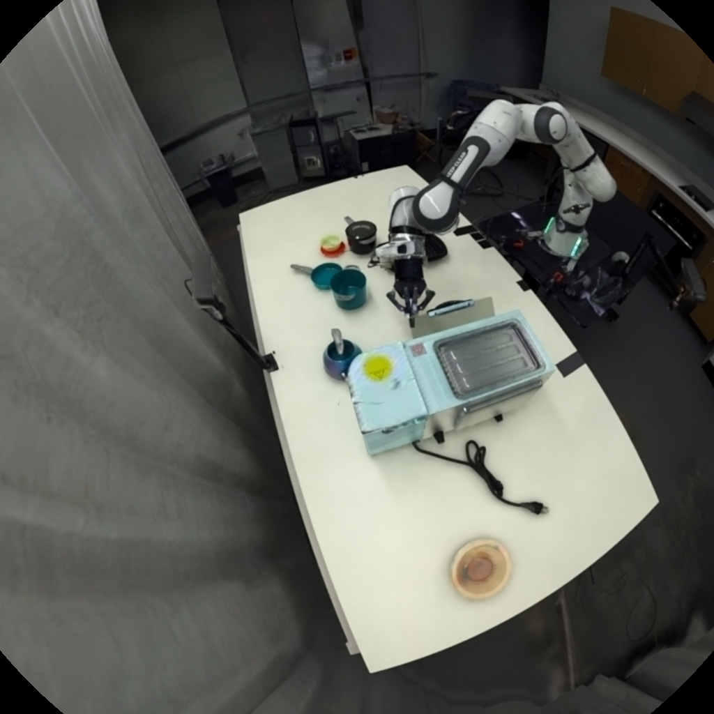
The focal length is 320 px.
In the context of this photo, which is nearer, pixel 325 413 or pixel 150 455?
pixel 150 455

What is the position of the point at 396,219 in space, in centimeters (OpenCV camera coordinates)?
(9.5, -33.0, 71.5)

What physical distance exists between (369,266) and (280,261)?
52.0 cm

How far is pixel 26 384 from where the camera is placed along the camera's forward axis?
0.25 metres

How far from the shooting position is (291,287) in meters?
1.09

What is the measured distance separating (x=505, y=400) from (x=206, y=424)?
2.350ft

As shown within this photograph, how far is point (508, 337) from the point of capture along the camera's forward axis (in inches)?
26.44

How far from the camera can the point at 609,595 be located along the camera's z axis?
37.12 inches

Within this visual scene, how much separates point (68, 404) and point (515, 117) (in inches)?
41.12

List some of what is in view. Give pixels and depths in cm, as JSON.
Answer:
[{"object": "metal tray", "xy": [469, 355], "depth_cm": 66.2}, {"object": "mint-green toaster oven", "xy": [386, 408], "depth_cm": 60.8}, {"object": "beige bowl", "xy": [479, 547], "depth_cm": 60.0}, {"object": "teal frying pan", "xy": [319, 279], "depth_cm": 108.7}, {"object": "teal pot", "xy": [344, 287], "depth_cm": 105.2}]

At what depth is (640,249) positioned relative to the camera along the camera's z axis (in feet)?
2.62

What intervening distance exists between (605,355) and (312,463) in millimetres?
1954

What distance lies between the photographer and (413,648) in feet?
1.67

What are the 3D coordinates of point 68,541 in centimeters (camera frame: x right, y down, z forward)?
(-36.0, 23.0, 23.1)

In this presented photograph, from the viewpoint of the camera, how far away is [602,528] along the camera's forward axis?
0.57 m

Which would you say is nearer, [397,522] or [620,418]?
[397,522]

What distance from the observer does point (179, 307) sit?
2.691 ft

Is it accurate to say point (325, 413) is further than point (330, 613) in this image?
No
